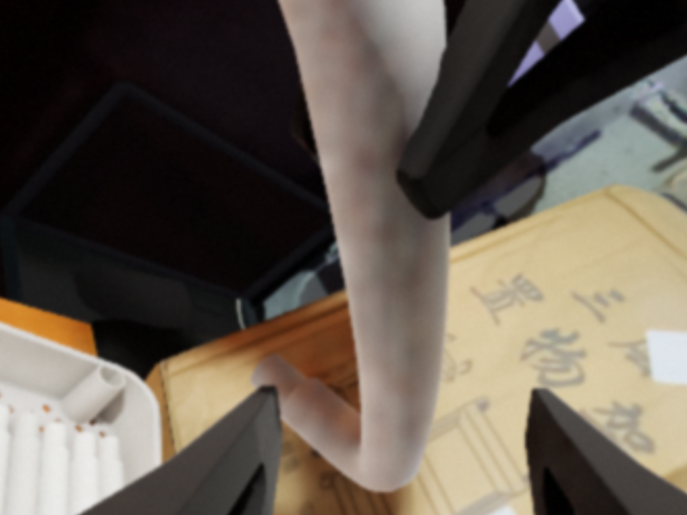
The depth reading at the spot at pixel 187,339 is 594 millimeters.
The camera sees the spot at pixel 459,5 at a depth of 122 millimeters.
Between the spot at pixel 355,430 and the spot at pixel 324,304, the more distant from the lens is the spot at pixel 324,304.
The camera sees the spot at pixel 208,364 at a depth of 472 millimeters.
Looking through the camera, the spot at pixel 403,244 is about 100 millimeters away.
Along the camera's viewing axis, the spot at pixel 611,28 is 109 millimeters out.
